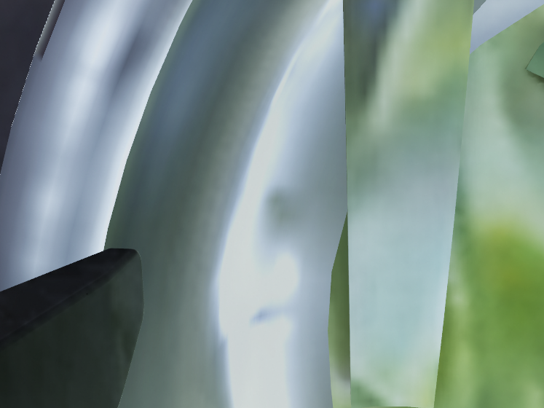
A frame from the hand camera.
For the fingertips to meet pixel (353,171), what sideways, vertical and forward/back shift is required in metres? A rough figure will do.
0.01 meters to the left / 0.00 meters up / 0.04 meters forward
